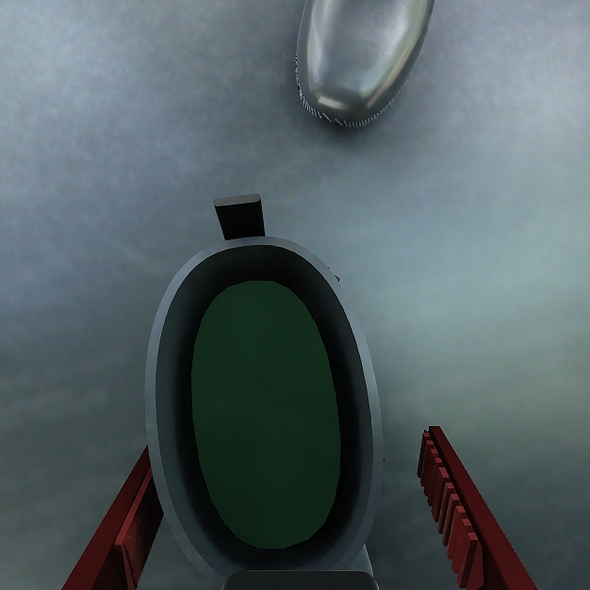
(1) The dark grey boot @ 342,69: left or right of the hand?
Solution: right
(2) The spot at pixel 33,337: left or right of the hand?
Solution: left
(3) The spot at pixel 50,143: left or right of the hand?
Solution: left
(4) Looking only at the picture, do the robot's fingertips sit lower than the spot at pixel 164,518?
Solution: no
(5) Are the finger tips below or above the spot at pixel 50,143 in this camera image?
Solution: below
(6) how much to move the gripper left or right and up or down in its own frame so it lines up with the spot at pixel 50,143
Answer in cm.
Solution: 16.4cm left / 11.2cm up
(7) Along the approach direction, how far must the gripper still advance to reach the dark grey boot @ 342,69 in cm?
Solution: 14.2cm
